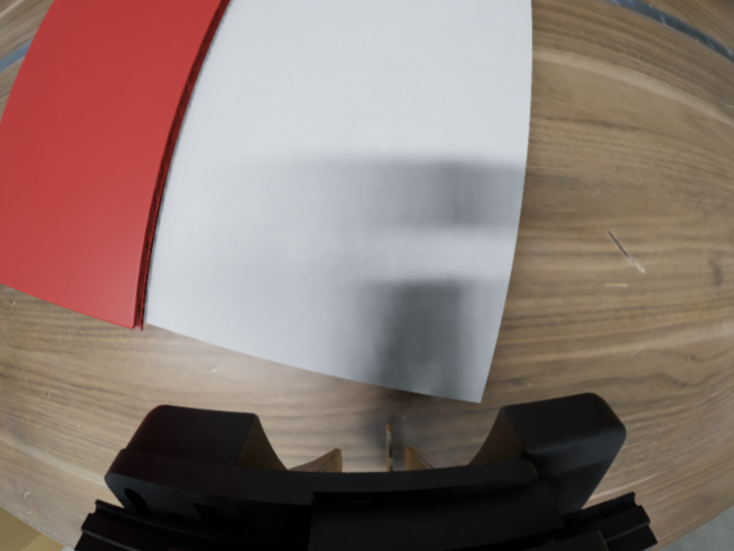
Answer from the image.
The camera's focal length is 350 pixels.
### Depth of point (107, 465) minus depth of point (287, 71)?
0.04 m

### what's the real distance point (653, 315) to point (287, 71)
0.24 m

### Determine the distance from point (107, 465) to point (281, 119).
0.24 m

### Estimate the camera's range to point (690, 87).
0.16 m

